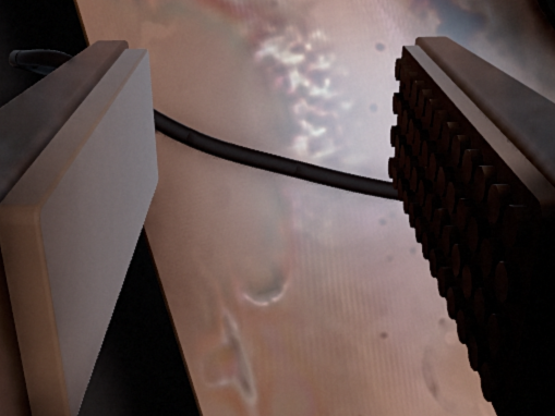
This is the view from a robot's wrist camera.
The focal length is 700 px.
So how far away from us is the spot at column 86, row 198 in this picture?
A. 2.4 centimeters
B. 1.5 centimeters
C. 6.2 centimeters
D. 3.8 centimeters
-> C
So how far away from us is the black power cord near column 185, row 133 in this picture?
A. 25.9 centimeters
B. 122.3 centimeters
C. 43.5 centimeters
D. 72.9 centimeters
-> A
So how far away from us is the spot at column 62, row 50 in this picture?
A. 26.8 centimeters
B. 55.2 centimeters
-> B
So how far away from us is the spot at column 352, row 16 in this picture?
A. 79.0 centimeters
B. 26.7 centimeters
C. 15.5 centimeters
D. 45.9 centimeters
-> B
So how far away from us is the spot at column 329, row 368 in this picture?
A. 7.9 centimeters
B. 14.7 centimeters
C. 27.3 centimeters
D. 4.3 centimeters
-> C
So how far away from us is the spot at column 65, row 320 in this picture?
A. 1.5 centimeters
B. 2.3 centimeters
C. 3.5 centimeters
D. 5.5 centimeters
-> D
